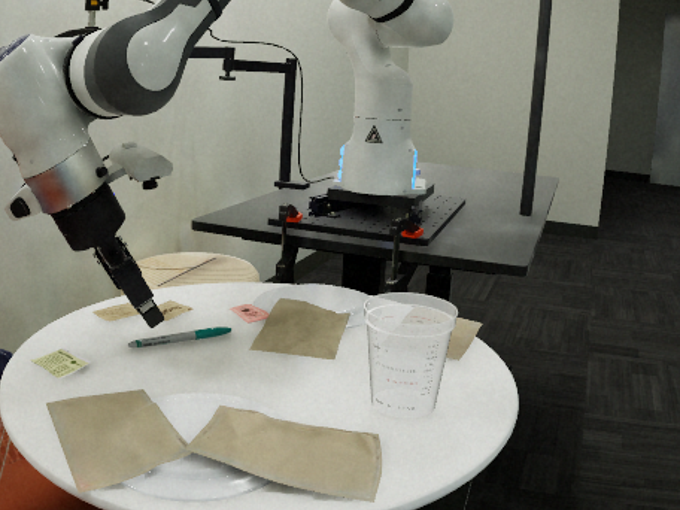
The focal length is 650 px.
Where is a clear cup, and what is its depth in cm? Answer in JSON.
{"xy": [409, 373], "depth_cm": 62.3}
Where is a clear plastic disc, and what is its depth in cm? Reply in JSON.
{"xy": [313, 294], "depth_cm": 95.5}
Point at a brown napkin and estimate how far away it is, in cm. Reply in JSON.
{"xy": [340, 460], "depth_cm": 55.1}
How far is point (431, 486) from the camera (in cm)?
52.8
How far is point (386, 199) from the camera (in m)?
1.22
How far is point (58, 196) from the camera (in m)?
0.61
